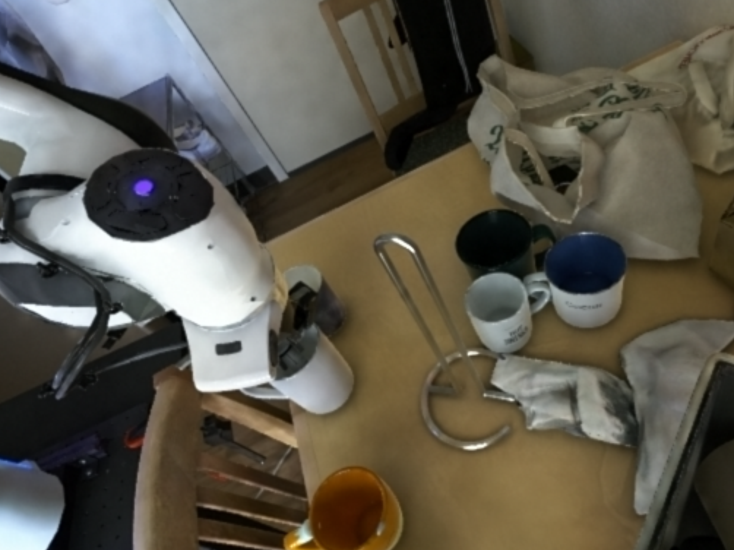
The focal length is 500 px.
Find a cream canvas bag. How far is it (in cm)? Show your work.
Position in the image: (527, 119)
Opposite edges: (475, 145), (694, 171)
Size in pixels = √((694 - 475)² + (171 - 145)²) = 221 px
Real size ≈ 35.5 cm
Distance from the camera = focal length · real size / size in pixels = 500 · 35.5 / 221 = 80.3 cm
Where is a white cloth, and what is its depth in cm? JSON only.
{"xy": [595, 414], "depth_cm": 54.4}
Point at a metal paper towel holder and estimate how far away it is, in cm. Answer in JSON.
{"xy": [385, 236], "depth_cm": 40.1}
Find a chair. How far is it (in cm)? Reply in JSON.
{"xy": [158, 539], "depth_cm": 54.0}
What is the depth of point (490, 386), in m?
0.641
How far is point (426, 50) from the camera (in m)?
1.385
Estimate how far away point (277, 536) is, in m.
0.719
